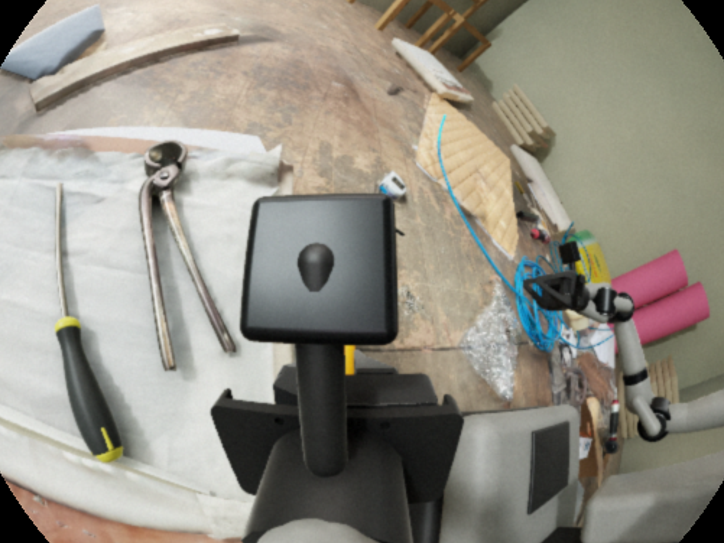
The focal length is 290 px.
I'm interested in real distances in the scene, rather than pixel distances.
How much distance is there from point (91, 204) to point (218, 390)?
22.4cm

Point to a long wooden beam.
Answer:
(123, 54)

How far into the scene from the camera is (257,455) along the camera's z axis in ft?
0.334

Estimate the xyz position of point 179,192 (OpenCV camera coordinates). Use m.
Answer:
(-0.191, -0.082, 0.251)

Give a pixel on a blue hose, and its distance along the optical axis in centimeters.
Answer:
(520,266), 94.6 centimeters

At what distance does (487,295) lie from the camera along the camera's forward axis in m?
0.756

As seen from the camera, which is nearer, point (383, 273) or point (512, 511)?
point (383, 273)

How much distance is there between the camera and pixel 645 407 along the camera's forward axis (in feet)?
1.093

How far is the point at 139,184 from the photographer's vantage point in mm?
224

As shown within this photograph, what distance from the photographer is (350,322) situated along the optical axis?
68 millimetres

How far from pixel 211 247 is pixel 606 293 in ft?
2.163

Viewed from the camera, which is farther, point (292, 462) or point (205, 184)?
point (205, 184)

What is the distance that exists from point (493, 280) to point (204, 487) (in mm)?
836

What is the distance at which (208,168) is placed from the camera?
0.281 meters

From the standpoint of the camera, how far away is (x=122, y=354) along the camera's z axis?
0.570 ft

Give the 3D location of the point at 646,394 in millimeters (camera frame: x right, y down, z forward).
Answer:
(598, 262, 349)

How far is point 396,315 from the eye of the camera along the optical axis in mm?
70

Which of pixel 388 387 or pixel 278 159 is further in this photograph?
pixel 278 159

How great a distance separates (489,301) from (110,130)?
0.886 meters

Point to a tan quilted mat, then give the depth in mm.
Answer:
(492,178), 1163 mm
